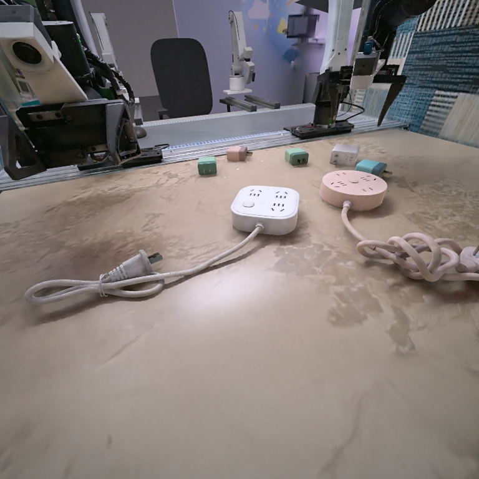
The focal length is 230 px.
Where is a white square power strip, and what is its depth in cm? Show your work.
Position in the image: (267, 206)
Opposite edges: (230, 206), (298, 213)
Size in the image = √((298 - 230)² + (213 - 206)²) = 68 px
Physical size ≈ 9.7 cm
Depth = focal length × physical size / size in the image = 230 × 9.7 / 68 = 32.8 cm
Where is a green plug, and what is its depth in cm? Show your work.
Position in the image: (296, 155)
Opposite edges: (285, 156), (308, 156)
Size in the image = 308 - 285 = 23 px
Physical size ≈ 5.5 cm
Depth = focal length × physical size / size in the image = 230 × 5.5 / 23 = 55.0 cm
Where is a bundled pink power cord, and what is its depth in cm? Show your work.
Position in the image: (463, 259)
Opposite edges: (415, 278), (422, 233)
Size in the image = √((422 - 415)² + (278 - 233)²) = 46 px
Physical size ≈ 4.8 cm
Depth = focal length × physical size / size in the image = 230 × 4.8 / 46 = 24.0 cm
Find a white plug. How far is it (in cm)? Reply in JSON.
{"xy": [340, 157], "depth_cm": 51.3}
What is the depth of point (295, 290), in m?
0.249
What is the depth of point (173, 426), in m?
0.161
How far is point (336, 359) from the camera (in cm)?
19.1
